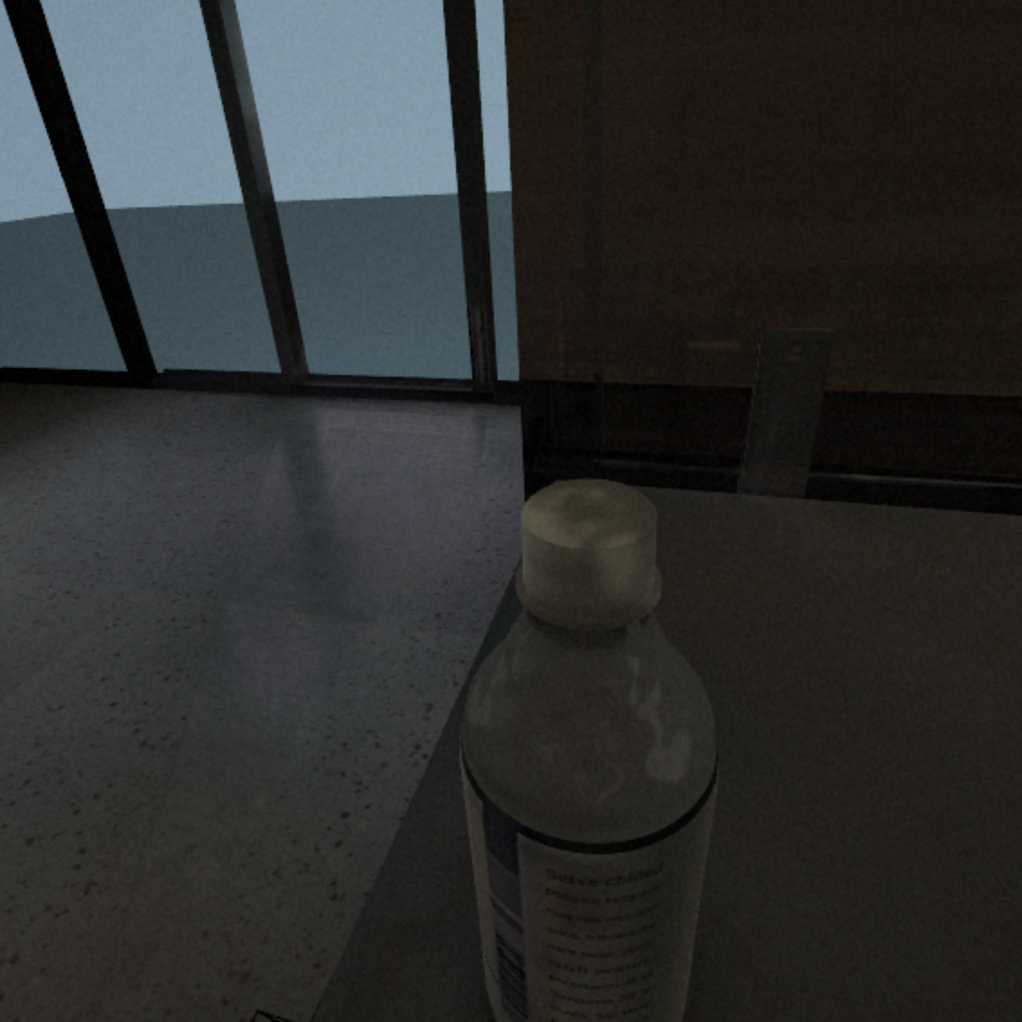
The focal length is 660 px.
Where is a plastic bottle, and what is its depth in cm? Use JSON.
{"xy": [572, 835], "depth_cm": 14.3}
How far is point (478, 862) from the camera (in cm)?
17.4
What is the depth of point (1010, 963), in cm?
23.6
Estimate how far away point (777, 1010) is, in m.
0.228
